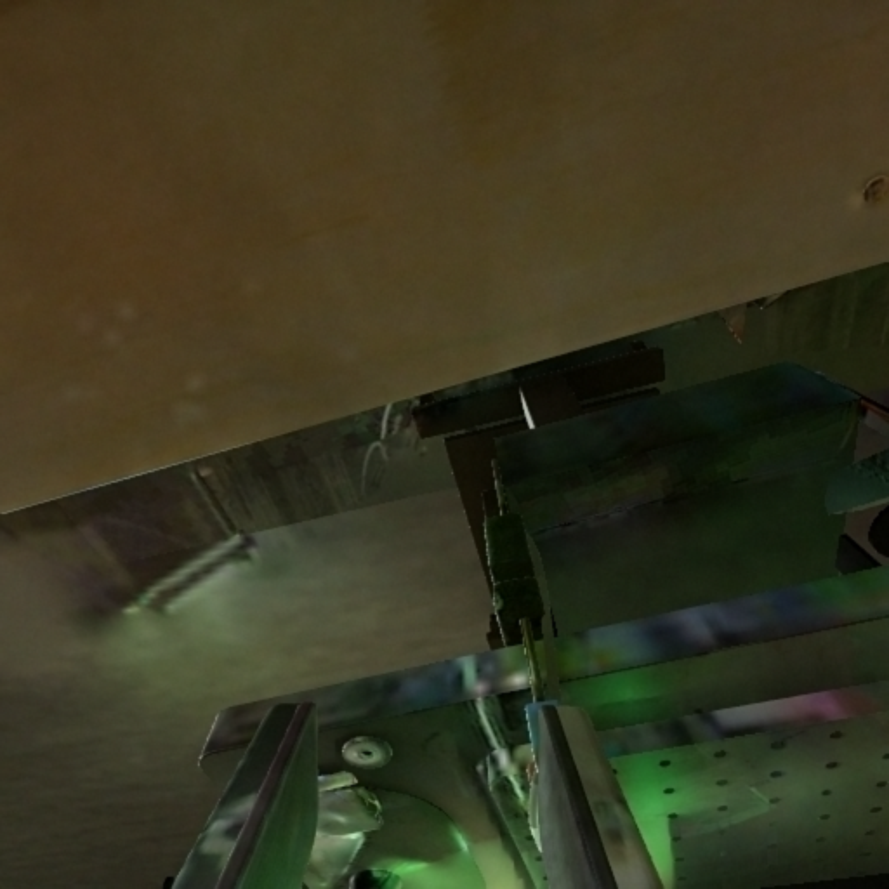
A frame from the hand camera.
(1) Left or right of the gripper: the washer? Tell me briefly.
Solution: Left, that's it.
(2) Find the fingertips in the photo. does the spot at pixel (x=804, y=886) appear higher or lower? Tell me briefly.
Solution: In the photo, the spot at pixel (x=804, y=886) appears lower than the fingertips.
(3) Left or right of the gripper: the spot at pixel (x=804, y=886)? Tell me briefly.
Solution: Right, that's it.
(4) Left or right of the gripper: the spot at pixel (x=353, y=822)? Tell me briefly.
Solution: Left, that's it.
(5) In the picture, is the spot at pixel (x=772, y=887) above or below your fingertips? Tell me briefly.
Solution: The spot at pixel (x=772, y=887) appears below the fingertips in the picture.
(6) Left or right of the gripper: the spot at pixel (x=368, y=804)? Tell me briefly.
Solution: Left, that's it.
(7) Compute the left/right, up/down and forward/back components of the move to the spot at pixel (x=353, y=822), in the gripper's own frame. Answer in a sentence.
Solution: Go 4.6 cm left, 17.0 cm down and 16.7 cm forward.
